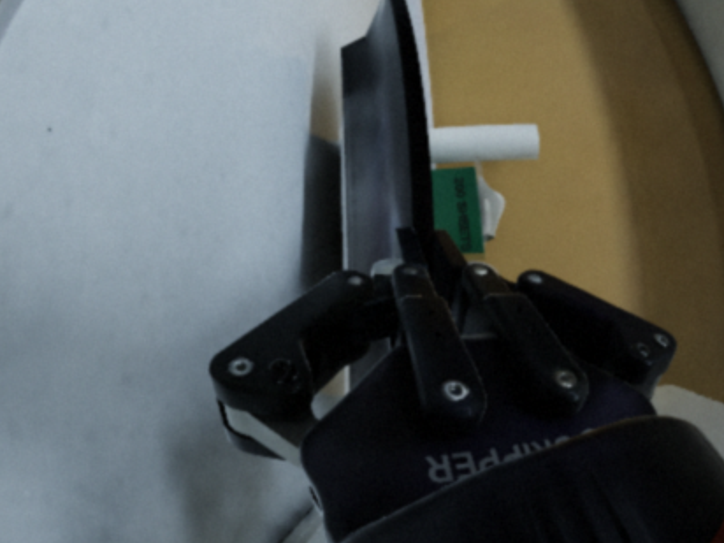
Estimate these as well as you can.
[INFO] the white roll at (501, 137) depth estimate: 52.6 cm
[INFO] distant one of the coffee machine tray at (387, 71), the spot at (659, 398): the spot at (659, 398)
[INFO] the spot at (394, 62) distance to camera: 18.0 cm
[INFO] nearer item, the spot at (376, 259) vs the spot at (612, 146): the spot at (376, 259)
[INFO] the coffee machine tray at (387, 71) / the spot at (571, 60) distance: 66.2 cm
[INFO] depth at the spot at (327, 473): 6.2 cm
[INFO] sensor-to-spot at (668, 202) distance: 53.5 cm
[INFO] camera depth of the spot at (571, 60): 61.6 cm
